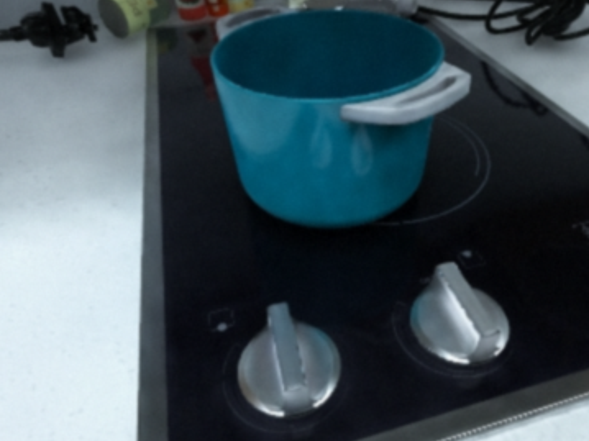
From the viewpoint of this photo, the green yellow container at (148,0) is 496 millimetres away.
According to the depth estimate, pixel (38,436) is 176 millimetres from the camera.
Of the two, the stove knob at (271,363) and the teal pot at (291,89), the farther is the teal pot.
